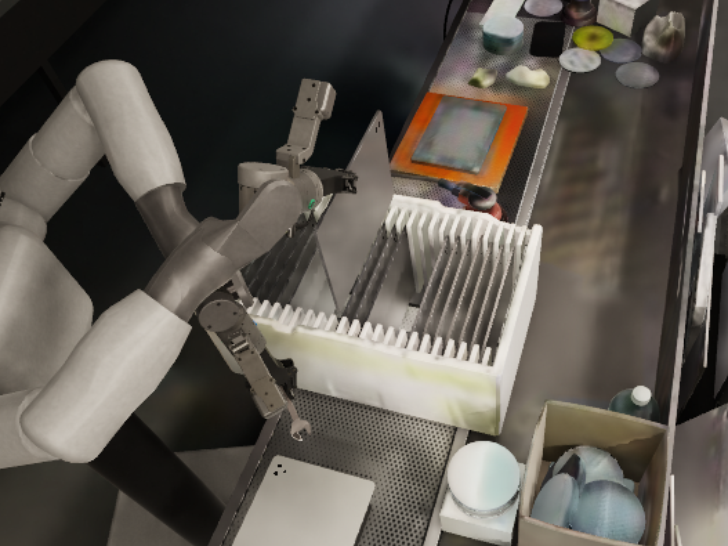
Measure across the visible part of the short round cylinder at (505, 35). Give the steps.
Real size ≈ 12.4 cm
Opposite edges: (482, 35), (523, 35)
Apparent size = 523 - 482 = 41 px
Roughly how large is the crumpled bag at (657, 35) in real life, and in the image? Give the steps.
Real size ≈ 11.6 cm
Opposite edges: (644, 33), (683, 39)
Apparent size = sqrt((683 - 644)^2 + (39 - 33)^2) = 39 px
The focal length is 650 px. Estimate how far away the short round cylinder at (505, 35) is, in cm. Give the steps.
Depth = focal length * real size / apparent size = 650 * 12.4 / 41 = 196.6 cm
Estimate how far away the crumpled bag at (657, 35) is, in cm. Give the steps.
Depth = focal length * real size / apparent size = 650 * 11.6 / 39 = 193.3 cm
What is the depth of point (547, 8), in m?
2.108
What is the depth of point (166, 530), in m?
1.783
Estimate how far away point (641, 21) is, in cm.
199.4
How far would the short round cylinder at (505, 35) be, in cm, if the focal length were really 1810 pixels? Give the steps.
Depth = focal length * real size / apparent size = 1810 * 12.4 / 41 = 547.4 cm
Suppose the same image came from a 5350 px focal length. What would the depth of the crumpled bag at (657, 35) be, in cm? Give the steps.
Depth = focal length * real size / apparent size = 5350 * 11.6 / 39 = 1591.3 cm
